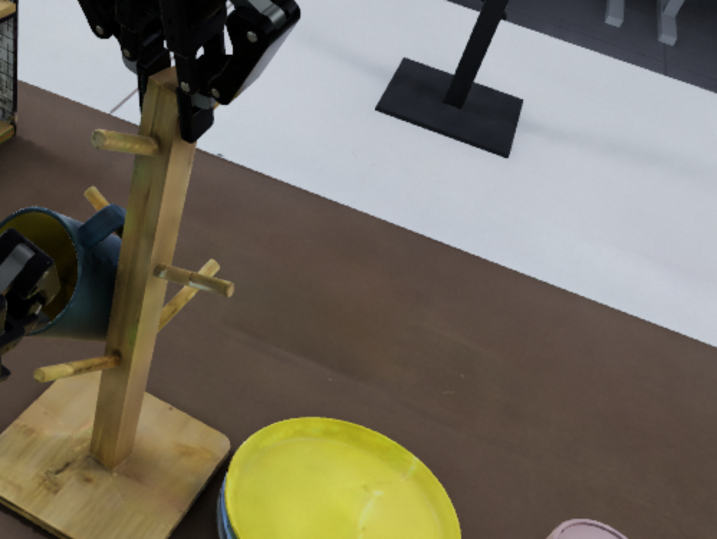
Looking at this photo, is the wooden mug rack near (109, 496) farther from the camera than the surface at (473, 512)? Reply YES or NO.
NO.
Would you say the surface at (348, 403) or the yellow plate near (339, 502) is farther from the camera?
The surface at (348, 403).
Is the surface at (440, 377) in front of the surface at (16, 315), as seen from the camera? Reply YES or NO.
NO.
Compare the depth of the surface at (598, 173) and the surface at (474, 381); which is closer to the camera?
The surface at (474, 381).
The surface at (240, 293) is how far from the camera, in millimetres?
876 mm.
